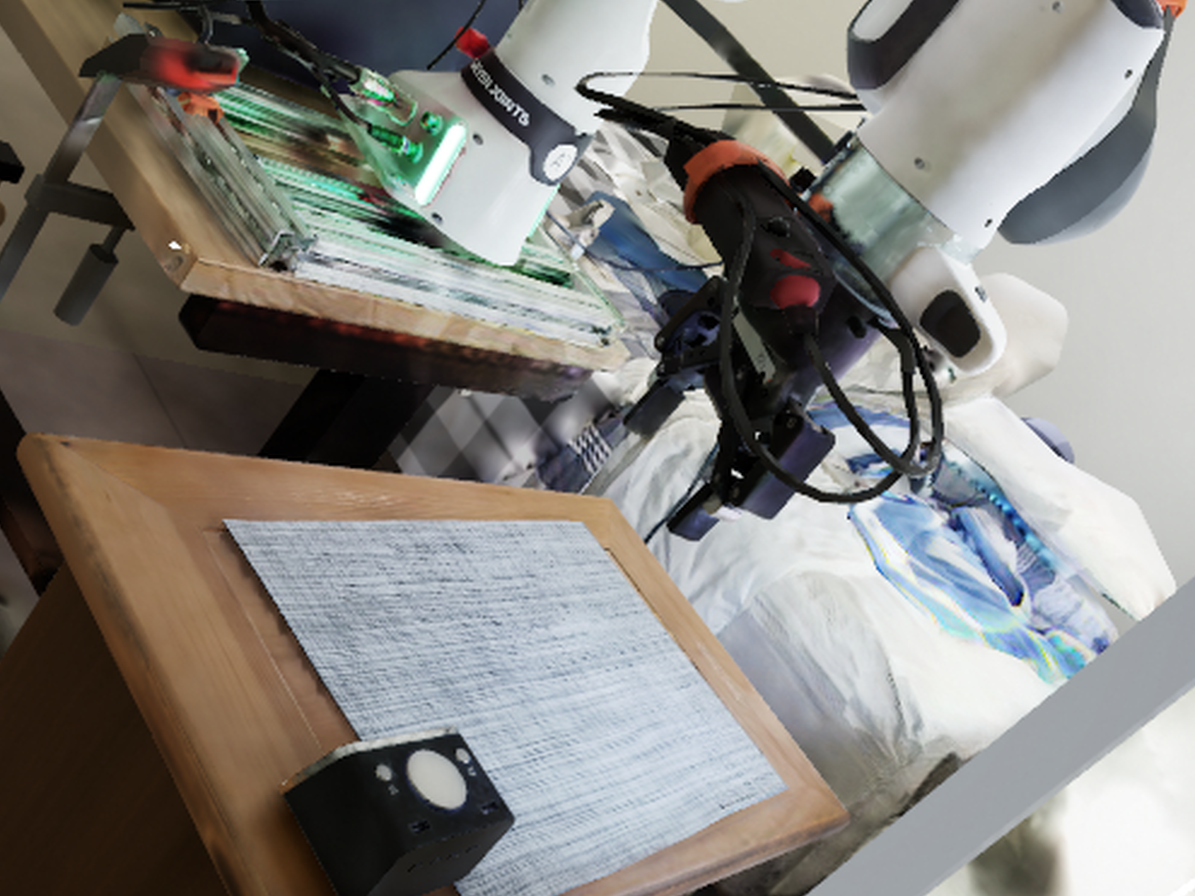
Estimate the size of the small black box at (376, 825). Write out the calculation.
Actual size ≈ 10.7 cm
Edges: (316, 859), (482, 768)
Size in pixels = √((482 - 316)² + (859 - 768)²) = 189 px
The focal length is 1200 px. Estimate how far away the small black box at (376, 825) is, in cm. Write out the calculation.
Depth = focal length · actual size / size in pixels = 1200 · 10.7 / 189 = 67.9 cm
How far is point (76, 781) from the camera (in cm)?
80.4
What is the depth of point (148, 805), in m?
0.76
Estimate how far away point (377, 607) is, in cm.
87.0
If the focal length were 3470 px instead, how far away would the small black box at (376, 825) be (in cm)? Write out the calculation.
Depth = focal length · actual size / size in pixels = 3470 · 10.7 / 189 = 196.4 cm
